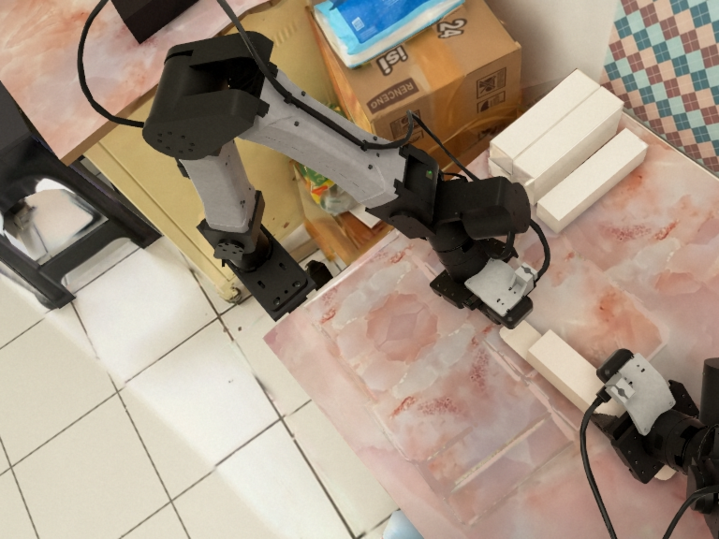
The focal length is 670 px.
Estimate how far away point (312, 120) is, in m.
0.629
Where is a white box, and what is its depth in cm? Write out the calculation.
Location: (511, 145)
Edges: (496, 162), (585, 74)
Span in the image = √((585 − 496)² + (162 − 74)²) = 125 px
True span ≈ 17.1 cm
Depth = focal length × true span / span in the image = 670 × 17.1 / 125 = 91.7 cm
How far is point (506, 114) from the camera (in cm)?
108.9
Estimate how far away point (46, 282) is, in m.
1.644
